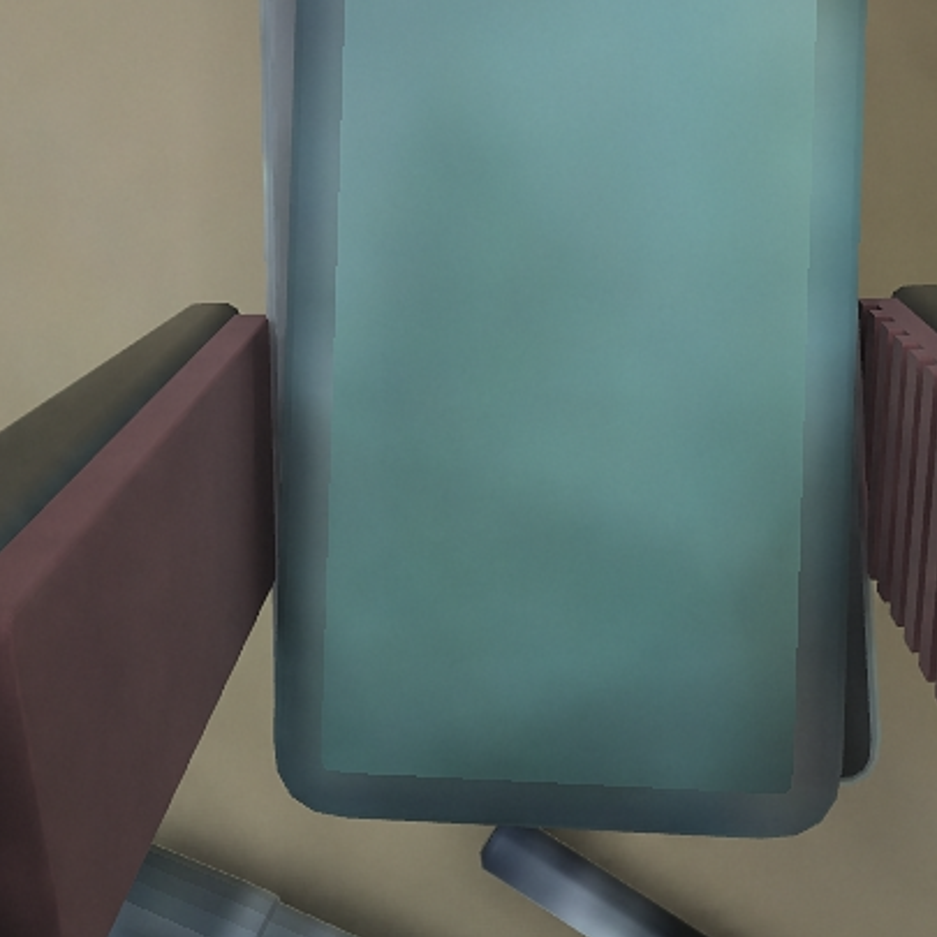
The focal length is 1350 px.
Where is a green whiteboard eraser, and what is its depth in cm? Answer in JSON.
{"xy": [669, 581], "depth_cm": 9.5}
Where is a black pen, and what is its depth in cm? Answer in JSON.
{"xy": [595, 917], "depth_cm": 19.6}
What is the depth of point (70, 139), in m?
0.203
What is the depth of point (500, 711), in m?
0.096
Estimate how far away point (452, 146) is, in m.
0.095
